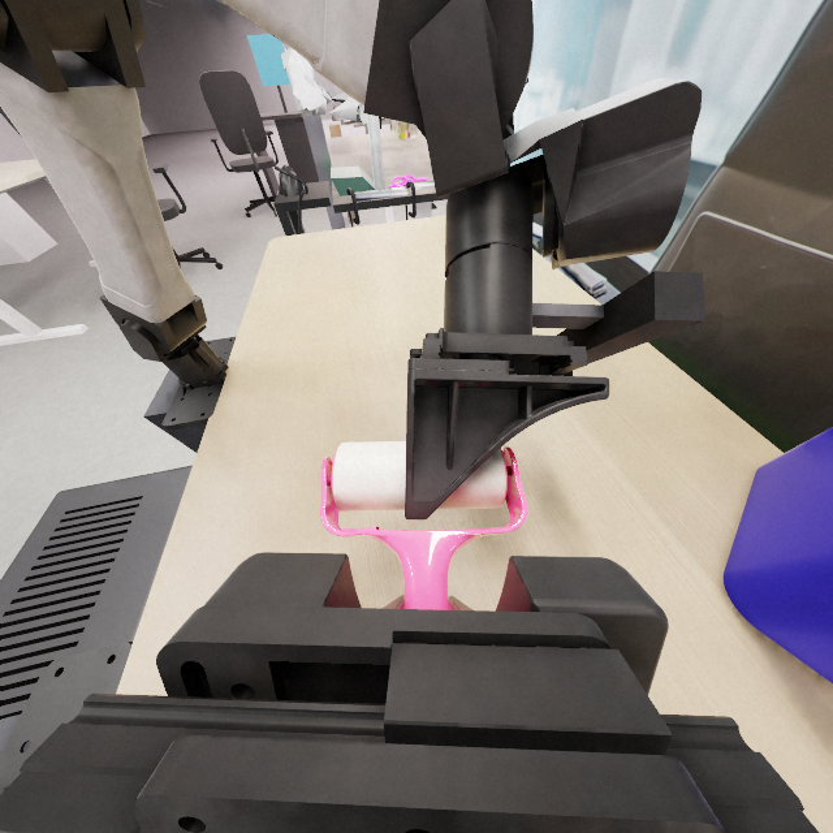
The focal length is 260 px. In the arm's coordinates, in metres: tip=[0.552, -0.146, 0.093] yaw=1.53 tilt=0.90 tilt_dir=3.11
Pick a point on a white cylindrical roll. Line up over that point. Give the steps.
White cylindrical roll: at (354, 467)
Going straight down, the gripper lands at: (427, 607)
Error right in the image: about -0.040 m
Error up in the image: about 0.060 m
Image right, in the arm's axes = (cos(yaw), sin(yaw)) = (cos(1.53), sin(1.53)) = (0.041, 0.999)
Image up, in the arm's axes = (-sin(yaw), cos(yaw)) = (-0.999, 0.041)
Move = error right * image right + error up * image up = -0.040 * (0.041, 0.999) + 0.060 * (-0.999, 0.041) = (-0.062, -0.038) m
Target = tip + move = (0.552, -0.146) + (-0.062, -0.038) = (0.490, -0.184) m
Distance to move = sqrt((-0.062)^2 + (-0.038)^2) = 0.073 m
Lined up to begin with (within 0.02 m)? 0.073 >= 0.02, so no
